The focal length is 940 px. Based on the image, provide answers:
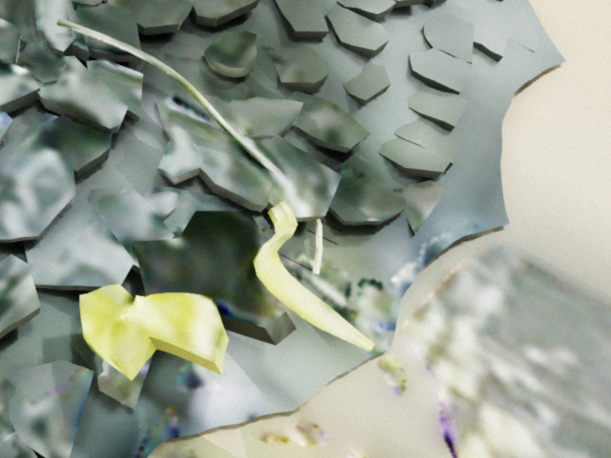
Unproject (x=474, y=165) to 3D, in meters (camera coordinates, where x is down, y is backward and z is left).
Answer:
(-0.018, -0.272, -0.049)

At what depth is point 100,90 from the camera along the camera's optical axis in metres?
0.239

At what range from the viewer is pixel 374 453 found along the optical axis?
232mm

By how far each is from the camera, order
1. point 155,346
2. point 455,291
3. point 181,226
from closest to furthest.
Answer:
point 155,346 < point 181,226 < point 455,291

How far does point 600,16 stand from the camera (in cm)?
31.6

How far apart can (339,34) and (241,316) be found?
9.7cm

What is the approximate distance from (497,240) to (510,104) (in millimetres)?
49

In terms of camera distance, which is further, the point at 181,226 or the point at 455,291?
the point at 455,291

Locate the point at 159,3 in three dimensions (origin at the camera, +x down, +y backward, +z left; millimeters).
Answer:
(-61, -254, 39)

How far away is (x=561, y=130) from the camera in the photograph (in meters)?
0.290

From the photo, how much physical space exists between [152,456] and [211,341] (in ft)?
0.117

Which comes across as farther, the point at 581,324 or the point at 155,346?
the point at 581,324

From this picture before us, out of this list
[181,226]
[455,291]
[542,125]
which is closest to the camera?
[181,226]

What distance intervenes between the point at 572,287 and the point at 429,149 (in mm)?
56

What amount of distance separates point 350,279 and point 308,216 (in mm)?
21

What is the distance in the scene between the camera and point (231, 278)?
0.222m

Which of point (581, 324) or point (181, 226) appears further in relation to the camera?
point (581, 324)

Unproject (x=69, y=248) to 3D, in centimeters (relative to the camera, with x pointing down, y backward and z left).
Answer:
(0.5, -22.6, 5.6)

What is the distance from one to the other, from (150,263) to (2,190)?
4.0 centimetres

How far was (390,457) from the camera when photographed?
232 millimetres

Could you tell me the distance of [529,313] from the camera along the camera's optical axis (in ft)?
0.845

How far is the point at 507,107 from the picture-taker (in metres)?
0.282

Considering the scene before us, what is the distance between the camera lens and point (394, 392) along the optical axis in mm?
240
